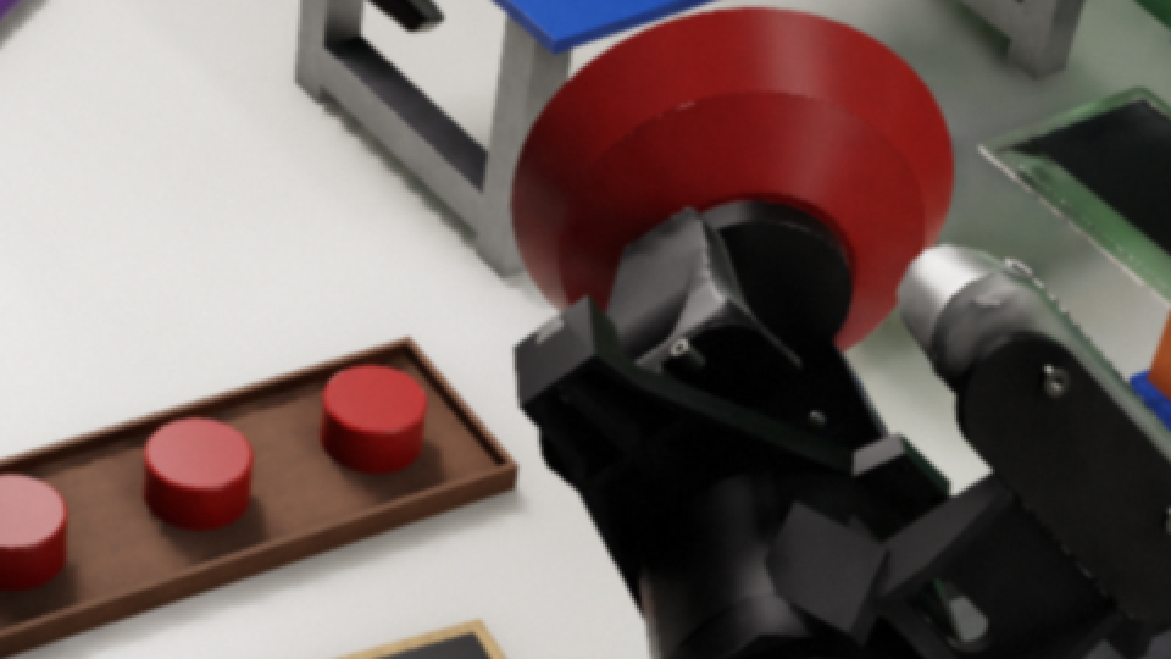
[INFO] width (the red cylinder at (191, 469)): 3.5 cm
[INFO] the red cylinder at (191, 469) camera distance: 99.4 cm
